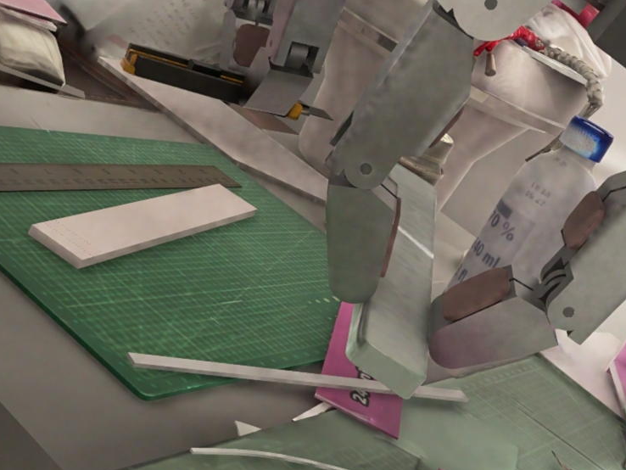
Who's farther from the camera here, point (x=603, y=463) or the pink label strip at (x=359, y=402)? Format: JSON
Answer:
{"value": "point (x=603, y=463)"}
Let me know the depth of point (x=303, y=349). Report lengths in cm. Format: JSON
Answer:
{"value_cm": 58}
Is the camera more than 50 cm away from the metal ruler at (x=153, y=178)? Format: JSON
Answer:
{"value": true}
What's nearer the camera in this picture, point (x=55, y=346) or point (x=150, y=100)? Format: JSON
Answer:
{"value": "point (x=55, y=346)"}
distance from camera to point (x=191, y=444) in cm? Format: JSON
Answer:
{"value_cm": 45}
